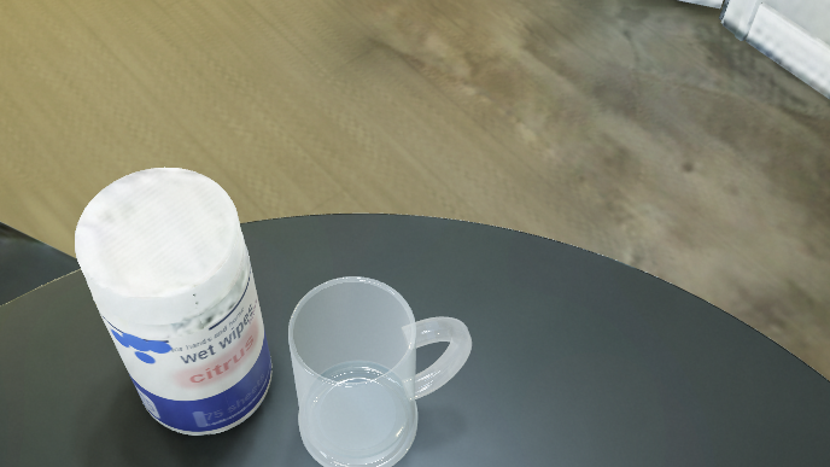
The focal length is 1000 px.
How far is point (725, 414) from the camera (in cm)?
80.3
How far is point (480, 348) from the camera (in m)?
0.837
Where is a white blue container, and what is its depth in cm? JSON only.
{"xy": [177, 305], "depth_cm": 63.5}
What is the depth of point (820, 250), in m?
1.804
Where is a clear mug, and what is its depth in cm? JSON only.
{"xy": [345, 339], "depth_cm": 77.7}
